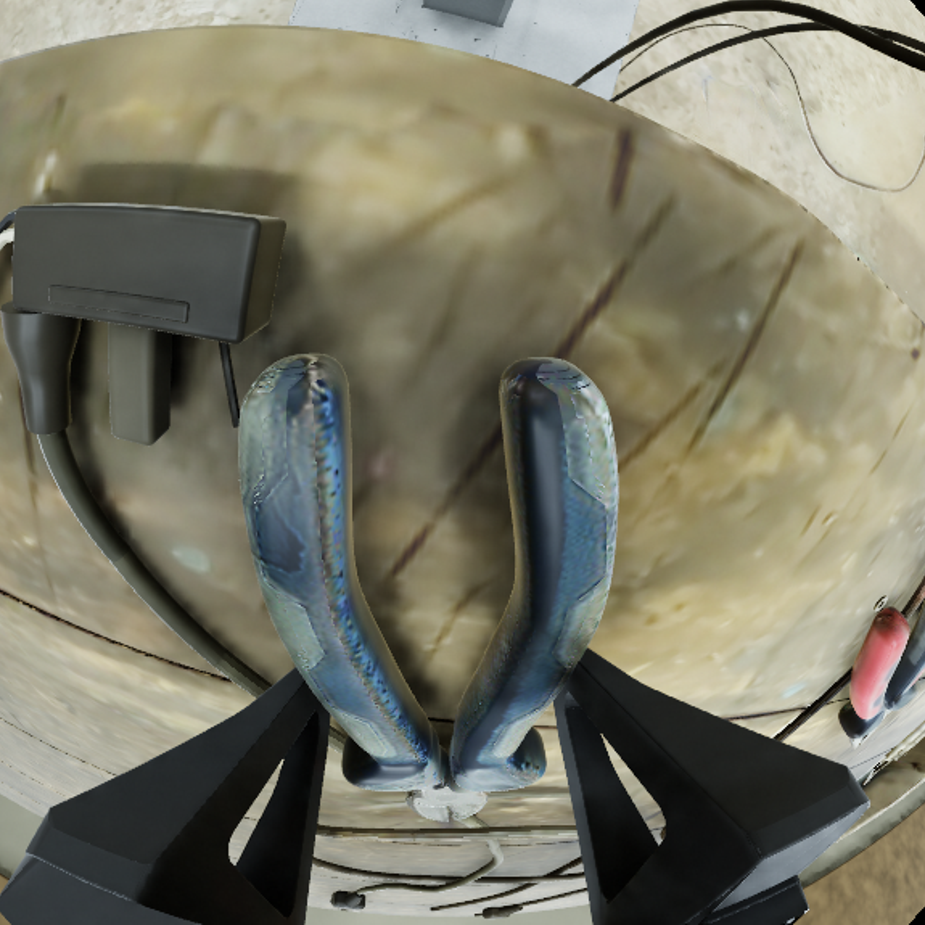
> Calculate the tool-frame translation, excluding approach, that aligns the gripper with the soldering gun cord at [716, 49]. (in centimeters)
right by 18.5 cm and up by 27.8 cm
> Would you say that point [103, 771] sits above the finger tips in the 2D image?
no
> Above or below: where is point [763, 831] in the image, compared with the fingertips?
below
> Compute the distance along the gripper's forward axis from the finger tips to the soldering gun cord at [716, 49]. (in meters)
0.166 m
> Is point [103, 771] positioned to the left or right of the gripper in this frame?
left
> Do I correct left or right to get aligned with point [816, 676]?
right
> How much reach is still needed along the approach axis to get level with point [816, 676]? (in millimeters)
12 mm
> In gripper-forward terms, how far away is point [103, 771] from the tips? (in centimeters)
2.6 cm
